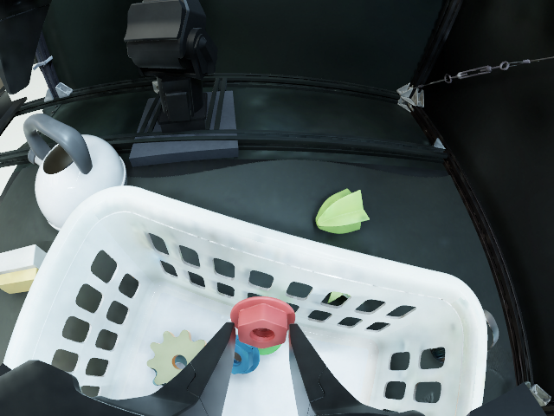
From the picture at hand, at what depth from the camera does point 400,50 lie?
373 millimetres

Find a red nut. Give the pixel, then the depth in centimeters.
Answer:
[248, 316], 11.4 centimeters

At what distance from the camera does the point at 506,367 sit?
0.181m

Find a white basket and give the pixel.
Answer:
(196,229)

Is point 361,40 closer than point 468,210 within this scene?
No

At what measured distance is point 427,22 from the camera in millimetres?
317

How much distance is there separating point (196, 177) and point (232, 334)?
217mm

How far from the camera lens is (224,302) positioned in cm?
20.6

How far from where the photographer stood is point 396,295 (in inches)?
5.32

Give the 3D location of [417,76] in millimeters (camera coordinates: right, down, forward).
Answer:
(284, -265, 410)

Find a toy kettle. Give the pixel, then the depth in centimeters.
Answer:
(70, 177), 19.3 centimeters

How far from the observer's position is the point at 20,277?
6.11 inches

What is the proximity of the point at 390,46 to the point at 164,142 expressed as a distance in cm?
41.5

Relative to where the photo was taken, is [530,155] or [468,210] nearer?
[530,155]

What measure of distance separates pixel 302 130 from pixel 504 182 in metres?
0.316

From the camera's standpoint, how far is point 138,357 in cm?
16.9

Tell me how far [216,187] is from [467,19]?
1.628 ft

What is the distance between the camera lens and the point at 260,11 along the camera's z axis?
1.086ft

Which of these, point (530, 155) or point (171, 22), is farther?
point (530, 155)

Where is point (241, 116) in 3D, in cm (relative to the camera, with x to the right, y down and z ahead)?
(-5.4, -13.8, 36.5)
